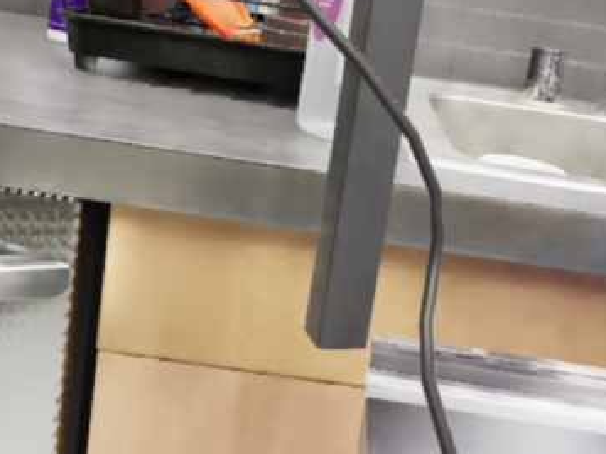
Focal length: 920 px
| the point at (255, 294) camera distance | 0.61 m. |
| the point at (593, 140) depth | 1.00 m. |
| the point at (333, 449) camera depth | 0.64 m. |
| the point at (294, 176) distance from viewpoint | 0.56 m. |
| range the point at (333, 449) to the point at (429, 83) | 0.54 m. |
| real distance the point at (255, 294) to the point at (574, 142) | 0.53 m. |
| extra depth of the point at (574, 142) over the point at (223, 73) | 0.24 m. |
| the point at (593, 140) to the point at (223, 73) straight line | 0.45 m. |
